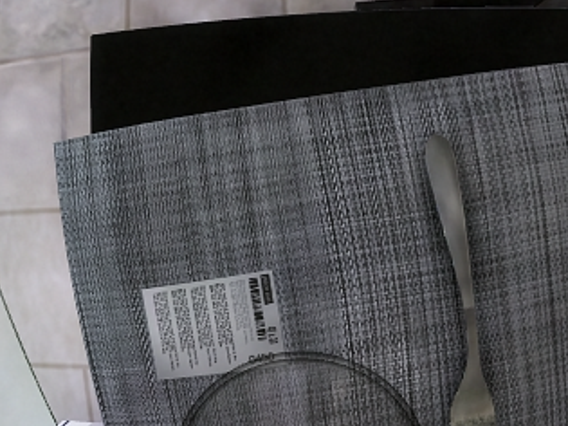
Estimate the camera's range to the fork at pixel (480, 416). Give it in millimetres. The depth is 247 millimetres.
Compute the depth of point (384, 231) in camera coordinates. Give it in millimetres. Maybe 252 millimetres.
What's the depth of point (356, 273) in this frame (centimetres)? Looks like 25.2 centimetres.
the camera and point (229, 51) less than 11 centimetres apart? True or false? False.
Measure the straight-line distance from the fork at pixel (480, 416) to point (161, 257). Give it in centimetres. Close to 17.1 centimetres.
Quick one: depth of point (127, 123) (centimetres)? 25.7 centimetres from the camera.
